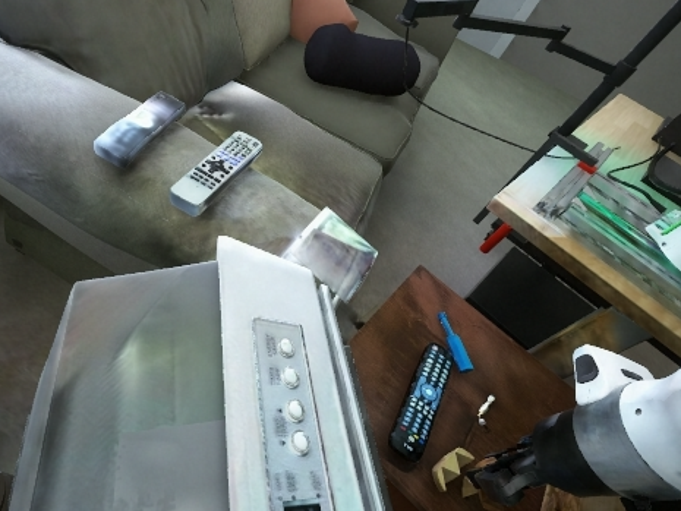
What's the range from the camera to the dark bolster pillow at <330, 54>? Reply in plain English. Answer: Depth: 1.357 m.
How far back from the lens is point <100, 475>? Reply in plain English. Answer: 0.229 m.
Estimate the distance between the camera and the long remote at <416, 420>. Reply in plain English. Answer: About 0.576 m from the camera.
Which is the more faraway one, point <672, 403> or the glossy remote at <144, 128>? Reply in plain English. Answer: The glossy remote at <144, 128>, by depth.
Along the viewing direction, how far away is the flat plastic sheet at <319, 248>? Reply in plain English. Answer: Estimated at 0.567 m.
